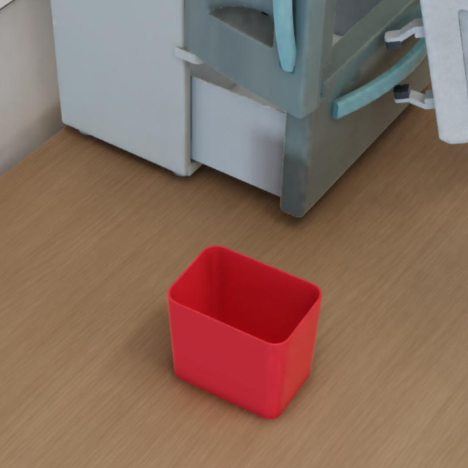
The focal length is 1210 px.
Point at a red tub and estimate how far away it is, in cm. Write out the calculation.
Location: (258, 365)
Endpoints: (167, 300), (312, 360)
Size in pixels = √((312 - 167)² + (360 - 300)²) = 157 px
Physical size ≈ 16.6 cm
Depth = focal length × physical size / size in pixels = 1210 × 16.6 / 157 = 127.9 cm
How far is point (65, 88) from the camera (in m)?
1.52
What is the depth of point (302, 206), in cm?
139.9
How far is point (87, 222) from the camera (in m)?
1.45
